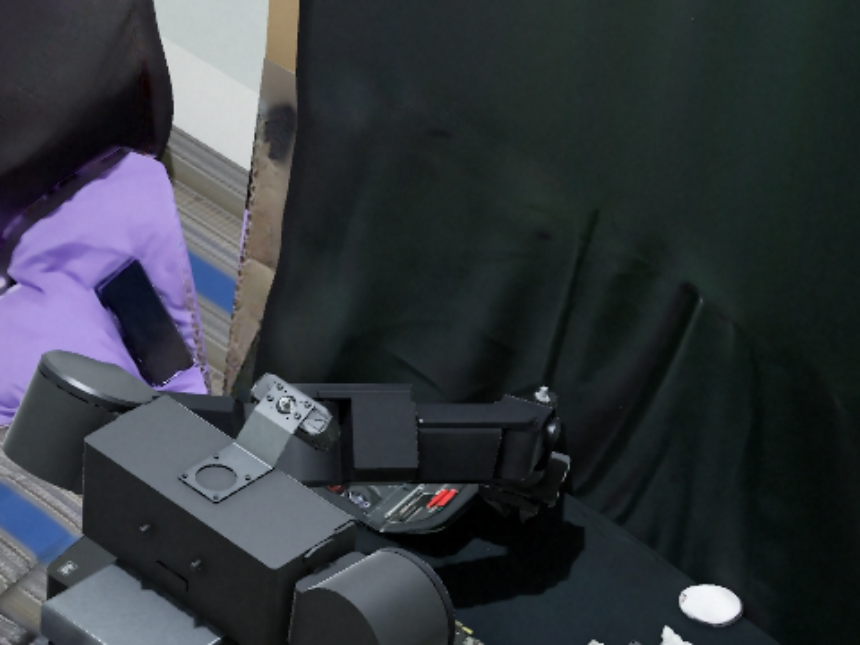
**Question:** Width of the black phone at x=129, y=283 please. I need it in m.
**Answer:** 0.06 m

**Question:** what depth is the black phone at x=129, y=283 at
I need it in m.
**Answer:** 5.05 m

